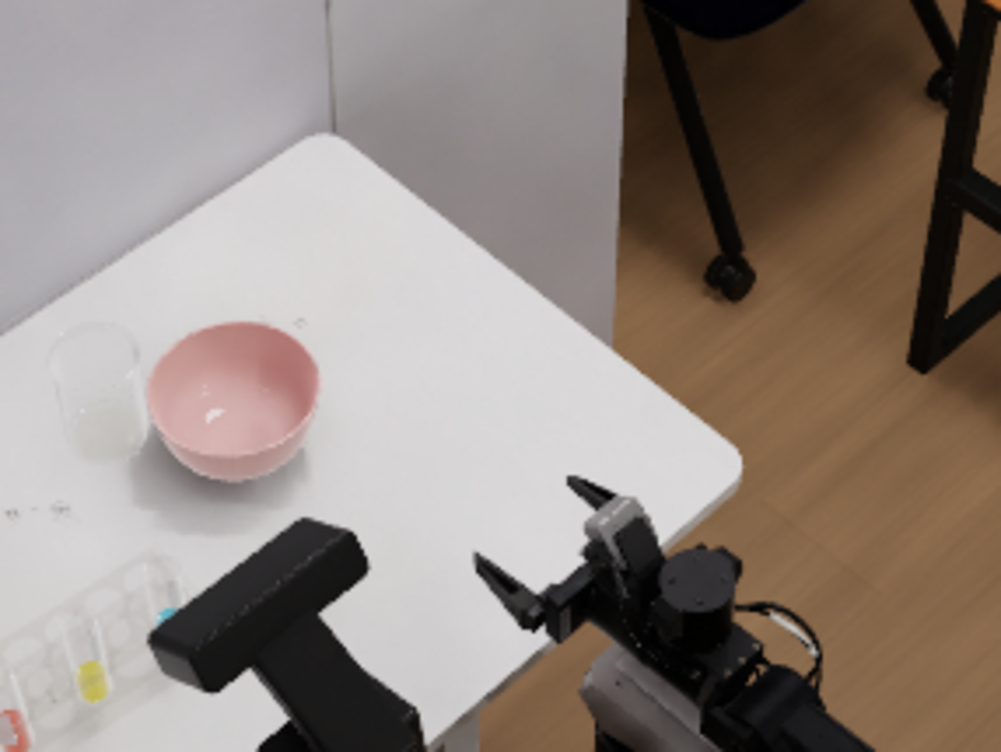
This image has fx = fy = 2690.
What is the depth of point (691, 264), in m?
3.454
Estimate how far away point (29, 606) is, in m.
2.221
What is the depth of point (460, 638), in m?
2.207
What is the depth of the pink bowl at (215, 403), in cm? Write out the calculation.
Physical span ≈ 14.7 cm
Edges: (147, 400), (318, 400)
Apparent span = 318 - 147 = 171 px
Depth = focal length * physical span / apparent span = 2690 * 14.7 / 171 = 231.2 cm
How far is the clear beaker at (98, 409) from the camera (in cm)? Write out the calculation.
Physical span ≈ 12.4 cm
Edges: (89, 321), (104, 464)
Apparent span = sqrt((104 - 89)^2 + (464 - 321)^2) = 144 px
Depth = focal length * physical span / apparent span = 2690 * 12.4 / 144 = 231.6 cm
